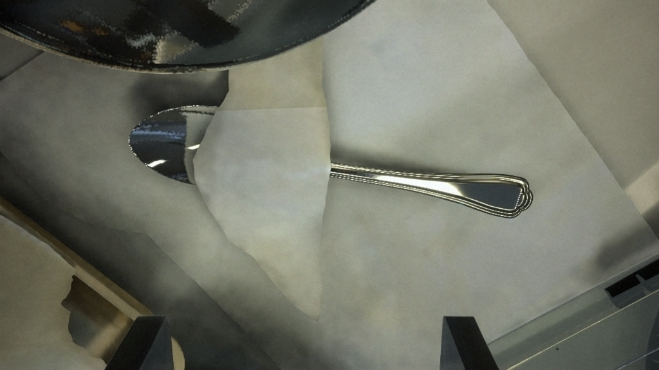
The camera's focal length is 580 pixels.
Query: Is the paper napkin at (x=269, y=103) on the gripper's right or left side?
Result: left
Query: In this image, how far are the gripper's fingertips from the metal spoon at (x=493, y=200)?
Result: approximately 5 inches
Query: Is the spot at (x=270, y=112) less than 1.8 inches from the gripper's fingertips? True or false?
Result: false
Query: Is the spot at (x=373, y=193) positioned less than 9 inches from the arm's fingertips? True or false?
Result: true
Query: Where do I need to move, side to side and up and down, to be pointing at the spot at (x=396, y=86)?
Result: 1 inch to the right, 2 inches up
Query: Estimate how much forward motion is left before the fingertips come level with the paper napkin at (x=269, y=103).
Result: approximately 4 inches
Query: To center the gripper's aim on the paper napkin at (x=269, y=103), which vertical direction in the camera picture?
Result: up
